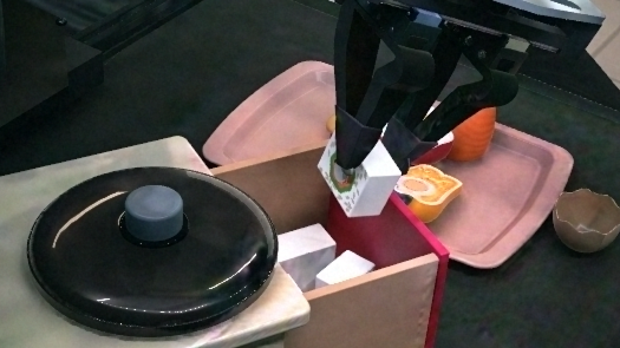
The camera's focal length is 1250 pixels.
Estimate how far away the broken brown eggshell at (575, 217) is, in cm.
75.0
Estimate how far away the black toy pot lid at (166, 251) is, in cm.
55.8
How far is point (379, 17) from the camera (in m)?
0.546
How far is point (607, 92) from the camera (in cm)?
205.5
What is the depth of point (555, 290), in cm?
74.9
